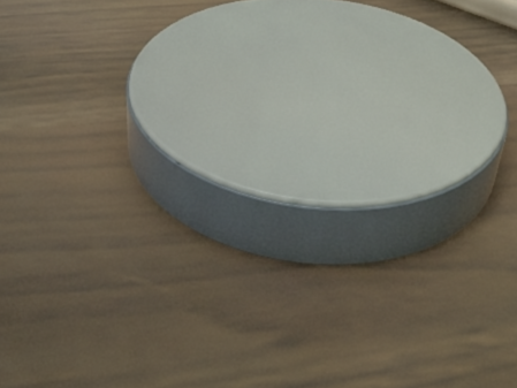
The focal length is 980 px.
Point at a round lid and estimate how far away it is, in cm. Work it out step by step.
Position in the image: (416, 152)
Edges: (126, 107), (501, 154)
Apparent size = sqrt((501 - 126)**2 + (154 - 107)**2) = 378 px
True size ~ 8.0 cm
Distance from the camera = focal length * true size / apparent size = 980 * 8.0 / 378 = 20.7 cm
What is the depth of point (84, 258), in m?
0.195
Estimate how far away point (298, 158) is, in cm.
19.9
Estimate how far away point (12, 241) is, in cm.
19.7
